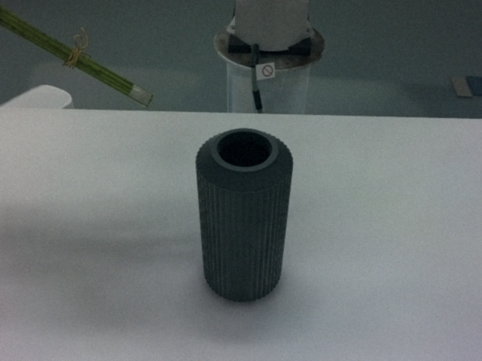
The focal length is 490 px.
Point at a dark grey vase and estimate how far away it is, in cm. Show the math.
Pixel: (239, 259)
Opposite edges: (199, 218), (288, 211)
Apparent size = sqrt((288 - 199)^2 + (218 - 211)^2) = 89 px
True size: about 9.2 cm
Depth = focal length * true size / apparent size = 490 * 9.2 / 89 = 50.7 cm
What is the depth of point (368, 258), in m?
0.621
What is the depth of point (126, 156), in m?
0.760
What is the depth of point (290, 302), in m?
0.573
